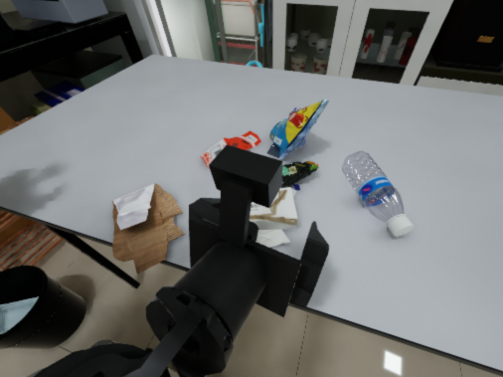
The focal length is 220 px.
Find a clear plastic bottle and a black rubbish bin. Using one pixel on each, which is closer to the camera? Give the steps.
Clear plastic bottle: at (369, 172), depth ≈ 37.9 cm
Black rubbish bin: at (51, 312), depth ≈ 80.6 cm
Compare the depths: 37.9 < 80.6
Answer: clear plastic bottle
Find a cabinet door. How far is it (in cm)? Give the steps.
Position in the image: (396, 16)
Opposite edges: (350, 23), (433, 42)
Apparent size = √((433 − 350)² + (42 − 23)²) = 85 px
True size ≈ 38.7 cm
Distance = focal length × true size / apparent size = 220 × 38.7 / 85 = 100.2 cm
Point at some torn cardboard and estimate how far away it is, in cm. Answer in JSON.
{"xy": [153, 222], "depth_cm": 37.7}
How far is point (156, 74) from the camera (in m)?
0.786
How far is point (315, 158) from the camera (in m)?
0.488
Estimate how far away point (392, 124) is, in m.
0.574
